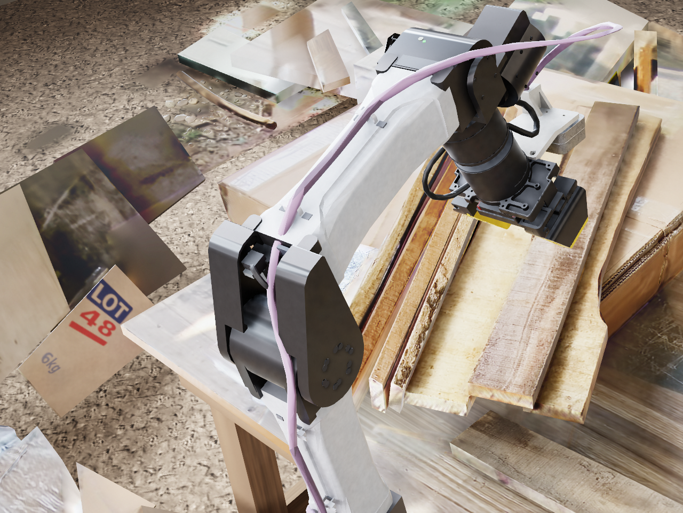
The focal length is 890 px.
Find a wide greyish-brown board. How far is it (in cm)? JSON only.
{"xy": [522, 362], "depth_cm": 96.4}
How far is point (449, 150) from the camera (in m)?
0.770
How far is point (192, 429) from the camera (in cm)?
212.8
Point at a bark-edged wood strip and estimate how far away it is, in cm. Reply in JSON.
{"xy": [414, 351], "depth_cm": 99.6}
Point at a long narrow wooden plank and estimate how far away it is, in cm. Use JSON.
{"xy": [566, 468], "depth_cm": 96.6}
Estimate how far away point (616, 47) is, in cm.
244.5
